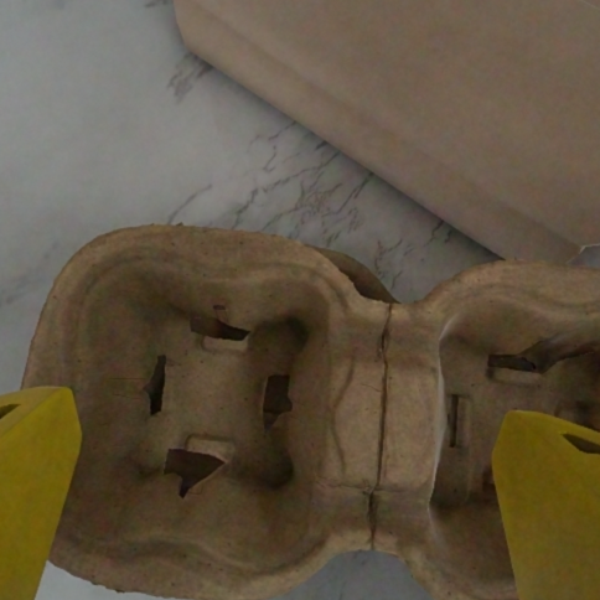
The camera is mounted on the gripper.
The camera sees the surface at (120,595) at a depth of 0.245 m.
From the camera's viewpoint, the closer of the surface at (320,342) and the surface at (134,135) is the surface at (320,342).
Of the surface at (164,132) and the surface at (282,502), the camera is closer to the surface at (282,502).
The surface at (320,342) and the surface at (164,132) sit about 0.153 m from each other.
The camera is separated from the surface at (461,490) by 0.200 m.
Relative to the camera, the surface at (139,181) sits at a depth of 0.267 m.
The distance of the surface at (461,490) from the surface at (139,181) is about 0.198 m.
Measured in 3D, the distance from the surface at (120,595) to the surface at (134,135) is 0.213 m.
